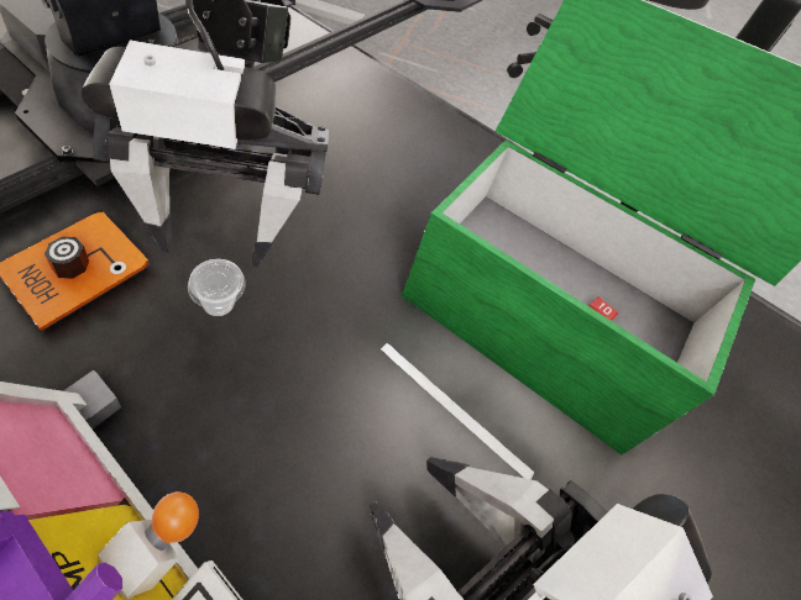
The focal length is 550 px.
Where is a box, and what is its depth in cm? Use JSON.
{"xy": [648, 82], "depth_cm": 41.0}
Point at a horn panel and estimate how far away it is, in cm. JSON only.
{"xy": [47, 277], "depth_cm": 46.6}
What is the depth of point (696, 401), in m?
0.35
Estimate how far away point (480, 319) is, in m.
0.45
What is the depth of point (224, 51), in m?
0.34
